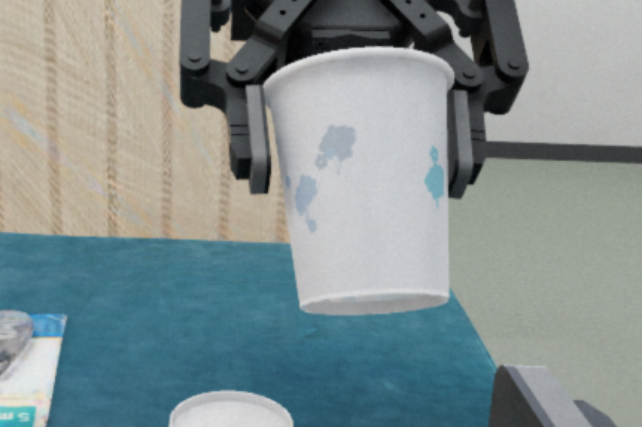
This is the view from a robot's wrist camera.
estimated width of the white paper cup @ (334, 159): 0.060m
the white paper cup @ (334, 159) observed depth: 0.317m
